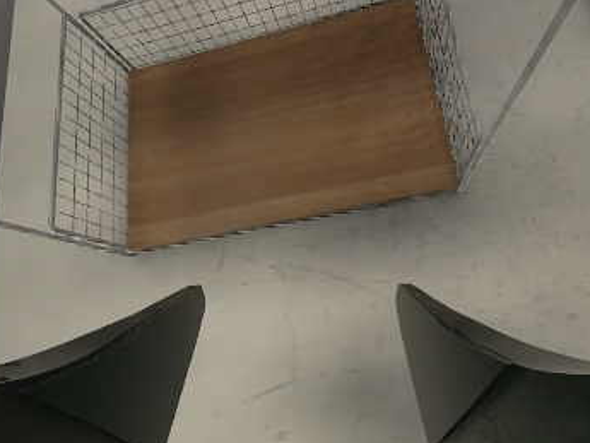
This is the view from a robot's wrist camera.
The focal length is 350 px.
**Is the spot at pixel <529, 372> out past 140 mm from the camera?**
No.

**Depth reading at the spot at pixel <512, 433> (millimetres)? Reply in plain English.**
The distance between the lens and the spot at pixel <512, 433> is 65 mm.

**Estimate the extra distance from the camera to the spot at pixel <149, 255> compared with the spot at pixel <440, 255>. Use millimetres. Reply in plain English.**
In this image, the spot at pixel <149, 255> is behind the spot at pixel <440, 255> by roughly 73 mm.

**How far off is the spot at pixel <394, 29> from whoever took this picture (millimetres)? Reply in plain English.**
The camera sees the spot at pixel <394, 29> at a depth of 312 mm.

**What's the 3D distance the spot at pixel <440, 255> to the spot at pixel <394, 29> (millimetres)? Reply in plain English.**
Measured point to point, the spot at pixel <440, 255> and the spot at pixel <394, 29> are 209 mm apart.

